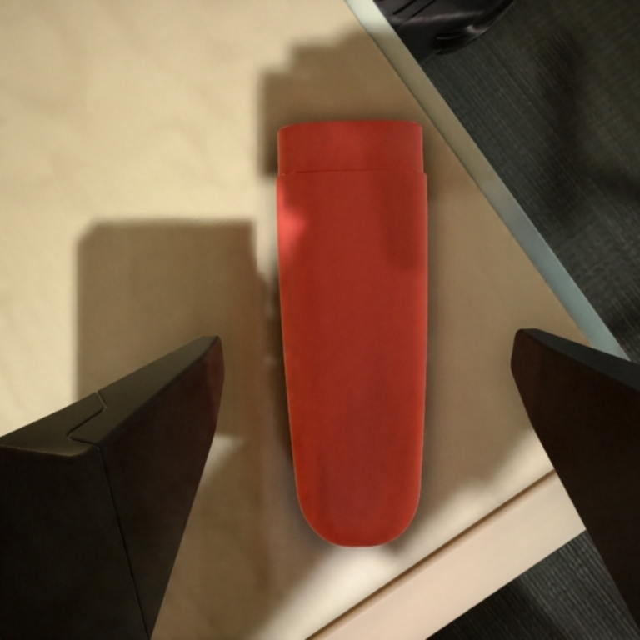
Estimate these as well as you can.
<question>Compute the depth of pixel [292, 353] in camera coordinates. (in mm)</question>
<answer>133 millimetres.</answer>
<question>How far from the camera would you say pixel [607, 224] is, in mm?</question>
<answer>832 millimetres.</answer>
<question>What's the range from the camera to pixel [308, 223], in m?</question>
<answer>0.132 metres.</answer>
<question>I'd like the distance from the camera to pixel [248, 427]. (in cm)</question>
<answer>15.2 centimetres.</answer>
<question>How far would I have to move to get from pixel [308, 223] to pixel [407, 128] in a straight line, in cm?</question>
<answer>3.8 centimetres.</answer>
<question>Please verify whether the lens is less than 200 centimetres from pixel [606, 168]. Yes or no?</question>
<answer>Yes.</answer>
